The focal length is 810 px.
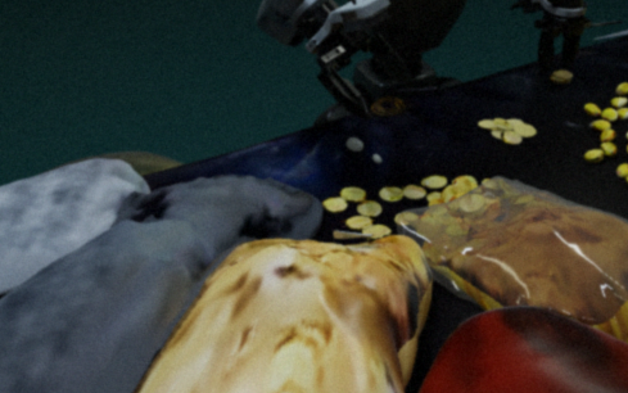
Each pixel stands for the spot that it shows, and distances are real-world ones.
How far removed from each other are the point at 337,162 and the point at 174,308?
16.84 inches

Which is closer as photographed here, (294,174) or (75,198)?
(75,198)

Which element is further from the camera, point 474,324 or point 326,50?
point 326,50

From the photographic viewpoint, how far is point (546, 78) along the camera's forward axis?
1.367 meters

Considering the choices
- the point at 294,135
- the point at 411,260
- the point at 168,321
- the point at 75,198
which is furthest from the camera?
the point at 294,135

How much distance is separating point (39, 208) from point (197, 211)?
0.670 feet

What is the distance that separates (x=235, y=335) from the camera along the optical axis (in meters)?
0.725

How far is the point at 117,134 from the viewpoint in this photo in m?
2.725

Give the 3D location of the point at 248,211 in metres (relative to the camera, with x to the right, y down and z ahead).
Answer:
(-0.078, 0.017, 0.971)

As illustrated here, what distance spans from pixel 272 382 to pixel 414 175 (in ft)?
1.680

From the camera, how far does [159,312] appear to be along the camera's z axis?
2.592ft

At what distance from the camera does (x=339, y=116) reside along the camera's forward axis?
1392 mm

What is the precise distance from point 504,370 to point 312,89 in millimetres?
2313

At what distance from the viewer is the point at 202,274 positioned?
2.823 ft

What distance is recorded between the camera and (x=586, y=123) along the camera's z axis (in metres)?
1.238

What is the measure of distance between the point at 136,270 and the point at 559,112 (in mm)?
750

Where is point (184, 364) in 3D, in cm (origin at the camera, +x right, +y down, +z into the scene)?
(-11.3, 14.6, 71.6)

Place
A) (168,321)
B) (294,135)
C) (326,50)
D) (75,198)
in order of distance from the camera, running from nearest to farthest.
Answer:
(168,321) < (326,50) < (75,198) < (294,135)

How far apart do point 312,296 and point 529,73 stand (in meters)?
0.795

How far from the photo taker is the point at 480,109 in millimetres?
1281

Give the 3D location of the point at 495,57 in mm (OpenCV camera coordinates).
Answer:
(721, -555, 3180)

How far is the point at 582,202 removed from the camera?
3.501 feet

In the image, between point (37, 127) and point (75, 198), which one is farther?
point (37, 127)
